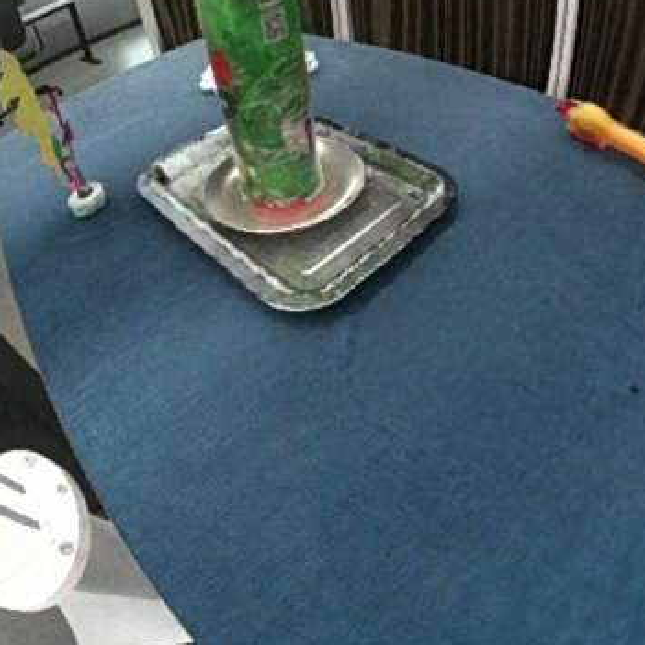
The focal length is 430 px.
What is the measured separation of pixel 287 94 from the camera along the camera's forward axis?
0.834 feet

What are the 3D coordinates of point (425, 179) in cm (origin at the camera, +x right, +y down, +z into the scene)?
(8.5, -11.4, 32.7)

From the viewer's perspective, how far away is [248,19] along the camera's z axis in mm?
205

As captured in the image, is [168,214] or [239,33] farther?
[168,214]

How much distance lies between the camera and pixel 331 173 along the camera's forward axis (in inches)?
13.93

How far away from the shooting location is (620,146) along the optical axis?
1.062 ft

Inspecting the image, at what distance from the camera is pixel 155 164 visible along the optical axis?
372 mm

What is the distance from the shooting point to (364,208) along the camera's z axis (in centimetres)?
32.5

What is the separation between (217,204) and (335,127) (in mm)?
140

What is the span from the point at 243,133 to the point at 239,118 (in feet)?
0.040

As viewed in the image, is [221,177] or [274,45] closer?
[274,45]

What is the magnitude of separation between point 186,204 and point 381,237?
175mm

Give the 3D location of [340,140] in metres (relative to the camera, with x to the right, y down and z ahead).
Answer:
(0.019, -0.169, 0.373)

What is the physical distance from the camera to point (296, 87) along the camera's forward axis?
0.839 ft

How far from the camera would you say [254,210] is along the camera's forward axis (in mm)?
333

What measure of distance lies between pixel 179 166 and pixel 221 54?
0.572 feet

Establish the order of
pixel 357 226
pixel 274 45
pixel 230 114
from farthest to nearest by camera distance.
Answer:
pixel 357 226, pixel 230 114, pixel 274 45
